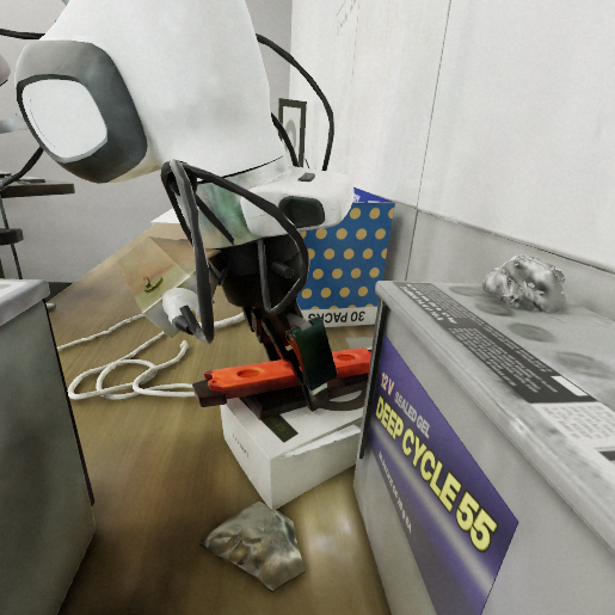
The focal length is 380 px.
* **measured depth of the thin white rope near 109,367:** 51.7 cm.
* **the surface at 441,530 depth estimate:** 17.9 cm.
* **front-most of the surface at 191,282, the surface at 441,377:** The surface at 441,377.
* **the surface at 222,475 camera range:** 36.0 cm.
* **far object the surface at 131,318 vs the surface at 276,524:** The surface at 131,318.
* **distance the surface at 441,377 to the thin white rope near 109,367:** 47.0 cm.
